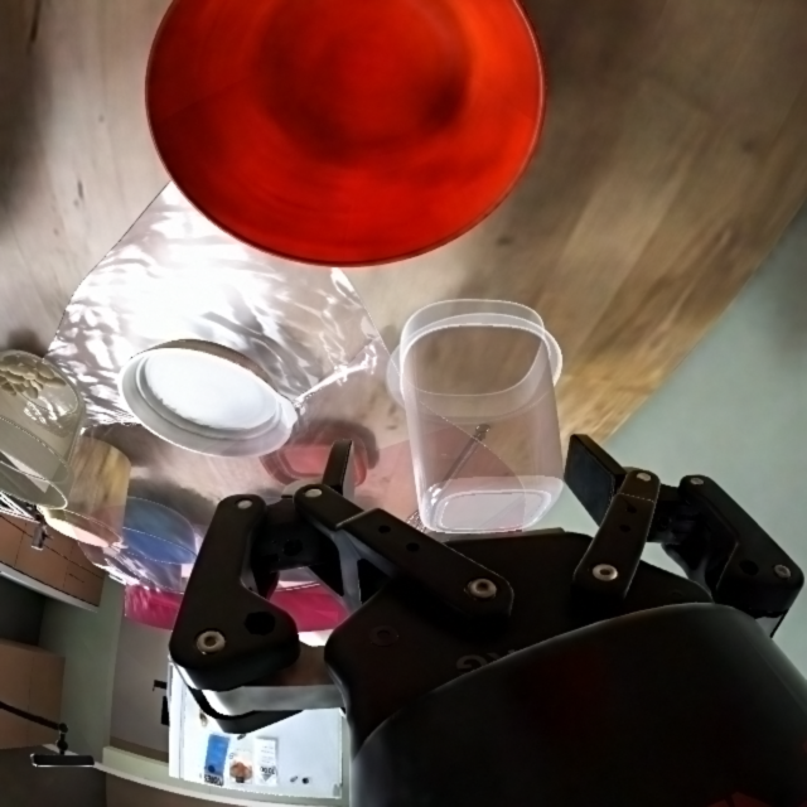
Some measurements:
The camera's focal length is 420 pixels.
Prompt: Report fingertip-to-surface at <178, 431> range. I need it in metres. Just the number.
Response: 0.165

Prompt: Say how far the tool tip is from the white lid seen at <154, 388>. I need it in metres. Just the number.
Response: 0.164

Prompt: What's the planar correction from the current tool axis to the surface at <61, 512> in metres? Just the number. Positive means right and up.
Response: (-0.253, -0.064)

Prompt: How far does the surface at <679, 419> sit from the gripper fingertips in metres? Just the number.
Response: 0.139

Prompt: What's the remaining forward stroke to the surface at <61, 512> in metres? Just the number.
Response: 0.027

